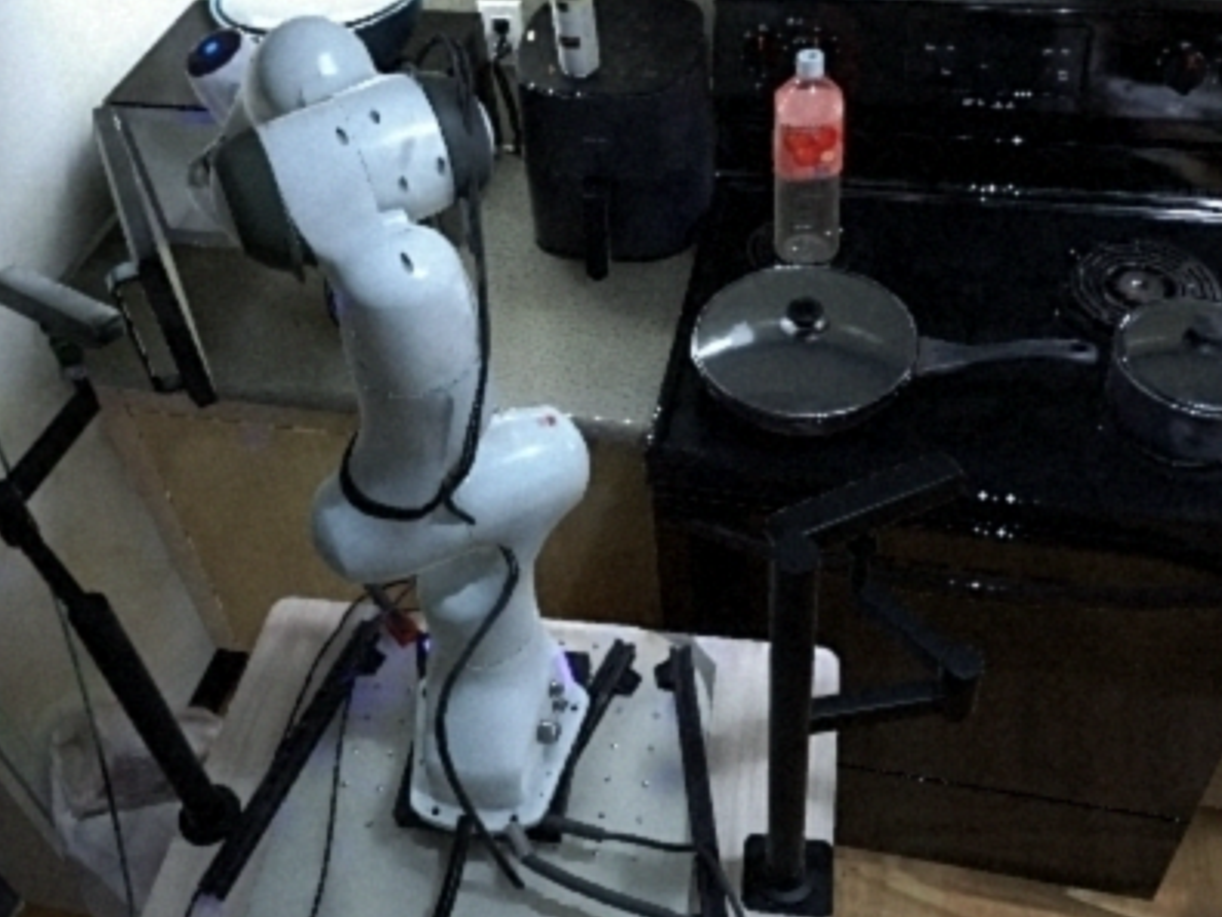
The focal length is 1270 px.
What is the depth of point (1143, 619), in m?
1.503
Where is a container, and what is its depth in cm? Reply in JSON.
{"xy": [575, 16], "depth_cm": 164.7}
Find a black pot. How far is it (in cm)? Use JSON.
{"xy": [1149, 412], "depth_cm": 141.6}
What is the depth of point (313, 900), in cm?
127.0
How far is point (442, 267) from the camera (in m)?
0.937
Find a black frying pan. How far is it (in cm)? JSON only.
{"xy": [1072, 350], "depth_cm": 146.3}
